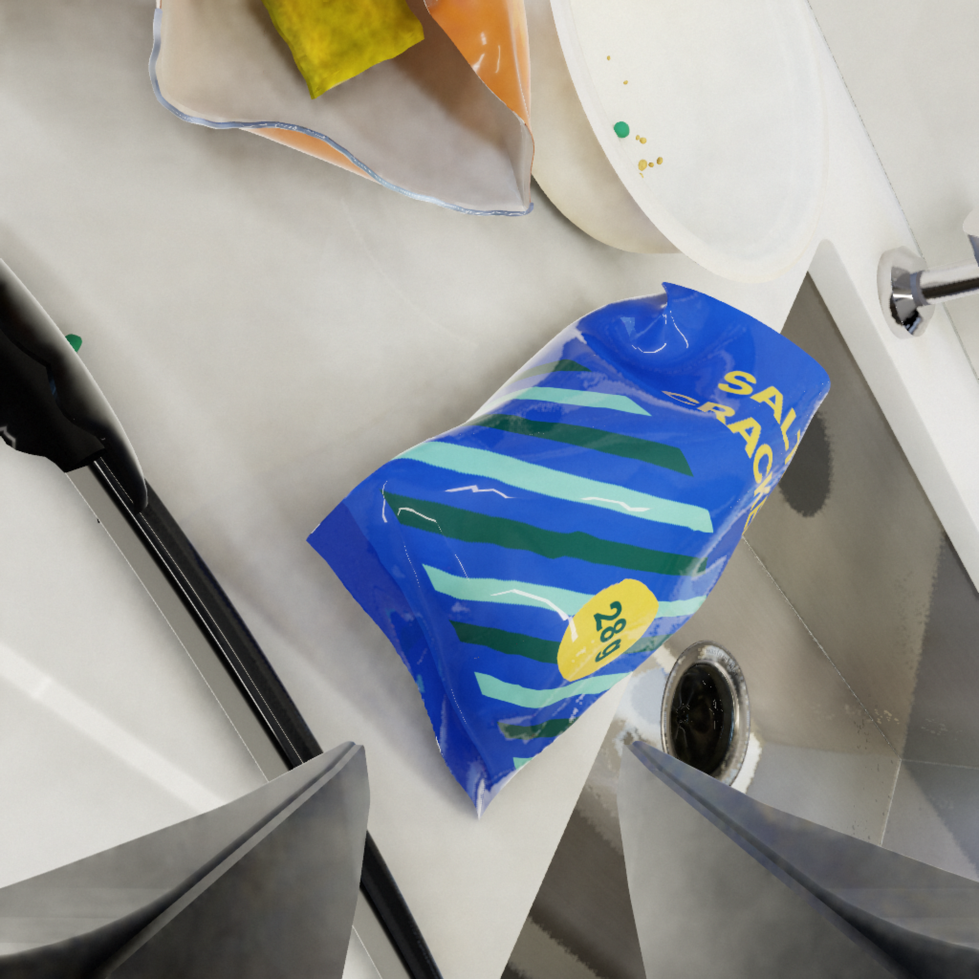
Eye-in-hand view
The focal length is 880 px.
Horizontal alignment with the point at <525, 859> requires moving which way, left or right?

right

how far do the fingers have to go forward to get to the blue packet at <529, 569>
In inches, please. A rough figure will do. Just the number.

4

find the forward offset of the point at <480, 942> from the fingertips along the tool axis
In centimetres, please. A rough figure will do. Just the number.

6

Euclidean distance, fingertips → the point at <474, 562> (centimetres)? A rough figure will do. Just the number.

9

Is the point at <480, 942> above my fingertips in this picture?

No

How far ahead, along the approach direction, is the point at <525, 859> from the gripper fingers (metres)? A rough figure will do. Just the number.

0.08

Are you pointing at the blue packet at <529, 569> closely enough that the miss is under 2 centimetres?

No

